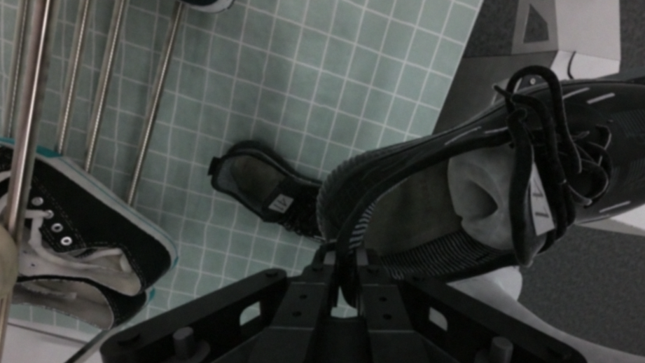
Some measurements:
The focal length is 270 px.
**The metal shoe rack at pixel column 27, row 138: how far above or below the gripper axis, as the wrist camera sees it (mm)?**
69 mm up.

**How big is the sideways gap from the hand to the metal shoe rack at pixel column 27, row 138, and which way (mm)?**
255 mm to the left.

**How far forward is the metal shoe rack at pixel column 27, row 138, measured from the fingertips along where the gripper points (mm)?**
76 mm.

